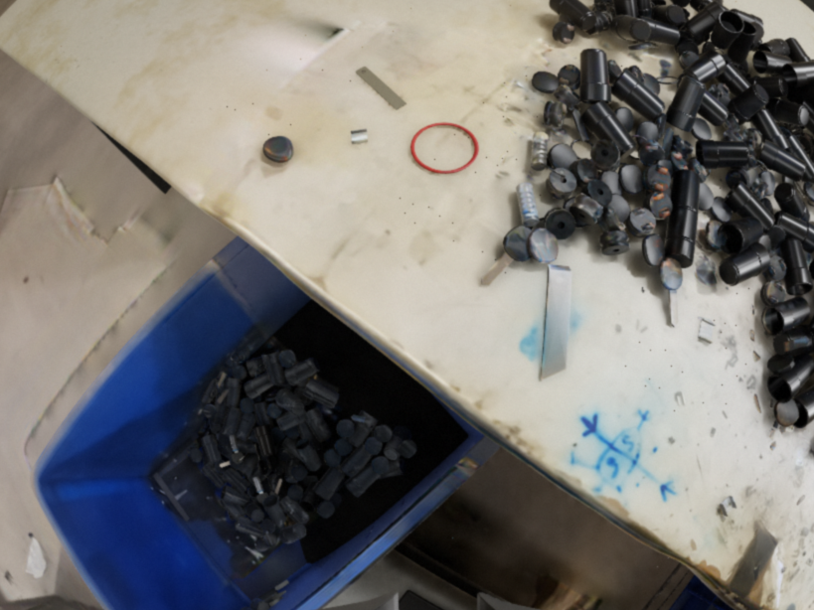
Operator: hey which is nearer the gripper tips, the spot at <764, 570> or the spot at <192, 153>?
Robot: spot at <764, 570>
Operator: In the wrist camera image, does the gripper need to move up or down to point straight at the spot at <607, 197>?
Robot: up
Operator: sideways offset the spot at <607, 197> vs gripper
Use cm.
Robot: right: 11.4
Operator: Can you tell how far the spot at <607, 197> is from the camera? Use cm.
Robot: 27.3
